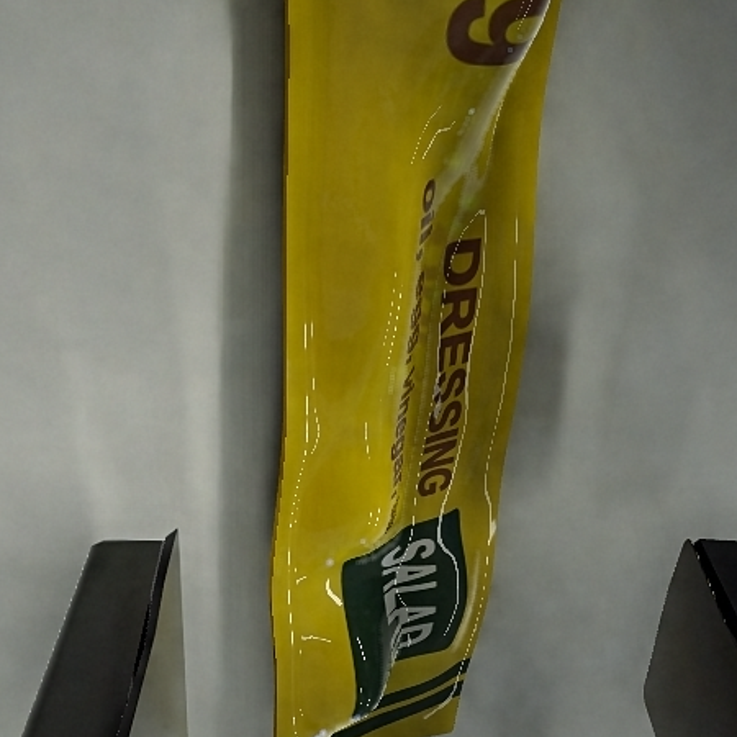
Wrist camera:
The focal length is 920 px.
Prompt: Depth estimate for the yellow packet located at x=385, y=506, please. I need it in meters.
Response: 0.09 m

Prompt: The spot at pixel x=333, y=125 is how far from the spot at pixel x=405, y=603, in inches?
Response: 2 in

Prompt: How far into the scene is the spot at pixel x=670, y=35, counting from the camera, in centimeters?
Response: 8 cm

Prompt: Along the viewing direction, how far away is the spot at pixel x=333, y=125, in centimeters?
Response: 7 cm

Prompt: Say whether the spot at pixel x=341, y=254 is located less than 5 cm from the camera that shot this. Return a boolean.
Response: false

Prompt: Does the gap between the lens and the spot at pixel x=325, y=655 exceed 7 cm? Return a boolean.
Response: true

